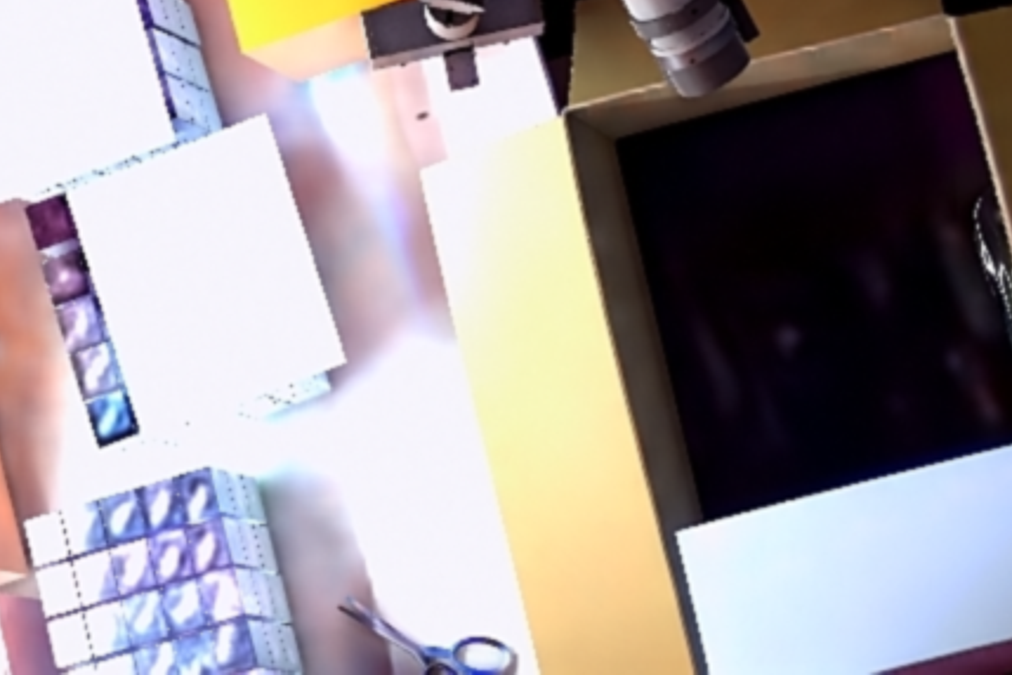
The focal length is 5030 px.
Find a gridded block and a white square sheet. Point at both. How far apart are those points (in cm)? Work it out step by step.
Gridded block: at (126, 518), depth ≈ 450.7 cm
White square sheet: at (230, 270), depth ≈ 451.6 cm
Gap in the image plane ≈ 24.0 cm
Depth gap = 451.6 - 450.7 = 0.9 cm
Total distance = √(gap in the image plane² + depth gap²) = √(24.0² + 0.9²) = 24.0 cm
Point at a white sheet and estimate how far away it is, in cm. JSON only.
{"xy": [76, 60], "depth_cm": 458.2}
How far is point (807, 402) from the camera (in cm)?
445.5
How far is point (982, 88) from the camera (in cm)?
428.5
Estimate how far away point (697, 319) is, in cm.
448.5
